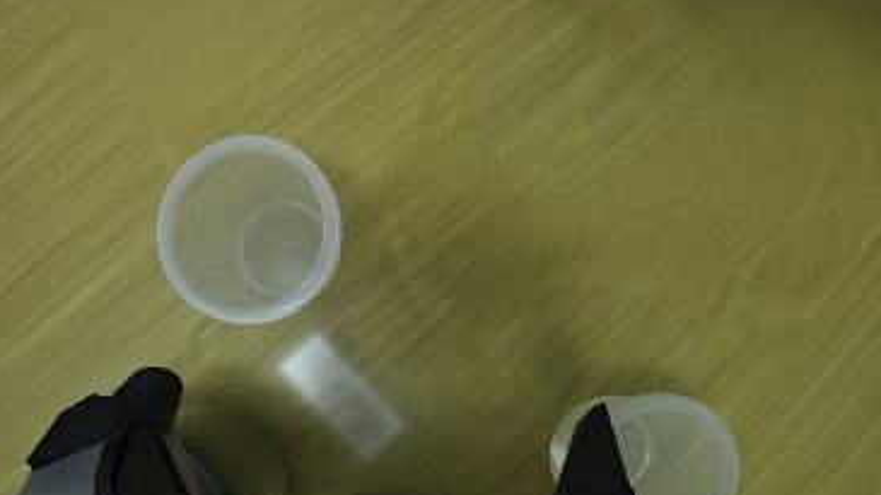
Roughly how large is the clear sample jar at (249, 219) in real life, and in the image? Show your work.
Actual size ≈ 5.6 cm
Edge pixels: (249, 135), (249, 322)
Size in the image = 322 − 135 = 187 px
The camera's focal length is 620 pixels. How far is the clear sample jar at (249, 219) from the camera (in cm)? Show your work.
Distance from the camera = focal length × actual size / size in the image = 620 × 5.6 / 187 = 18.6 cm
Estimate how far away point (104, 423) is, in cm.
8.4
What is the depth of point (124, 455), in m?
0.085
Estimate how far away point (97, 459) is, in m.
0.079
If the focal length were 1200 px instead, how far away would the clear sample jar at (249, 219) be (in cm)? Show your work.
Distance from the camera = focal length × actual size / size in the image = 1200 × 5.6 / 187 = 35.9 cm
